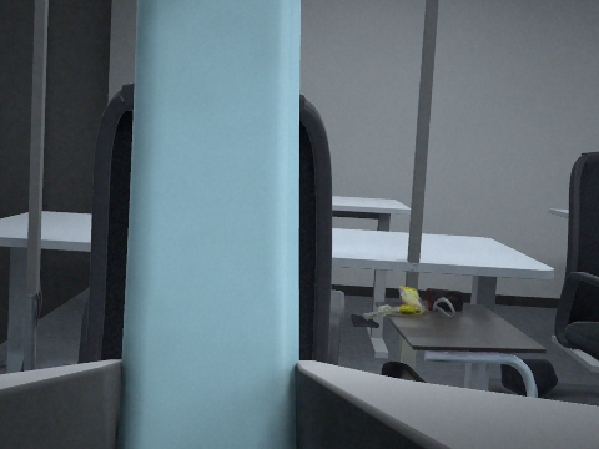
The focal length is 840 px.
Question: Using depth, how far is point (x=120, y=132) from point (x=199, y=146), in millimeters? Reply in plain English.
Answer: Measured point to point, point (x=120, y=132) and point (x=199, y=146) are 1416 mm apart.

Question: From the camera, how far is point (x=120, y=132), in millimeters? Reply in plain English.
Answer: From the viewpoint of this photo, point (x=120, y=132) is 1475 mm away.

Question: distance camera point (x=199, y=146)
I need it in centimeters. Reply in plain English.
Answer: Point (x=199, y=146) lies at roughly 10.1 cm from the camera.

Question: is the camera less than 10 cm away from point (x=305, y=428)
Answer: Yep.

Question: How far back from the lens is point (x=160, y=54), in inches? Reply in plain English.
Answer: The estimated depth of point (x=160, y=54) from the camera is 4.1 in.

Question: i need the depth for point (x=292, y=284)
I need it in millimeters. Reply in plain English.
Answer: From where the picture was taken, point (x=292, y=284) is about 95 mm away.

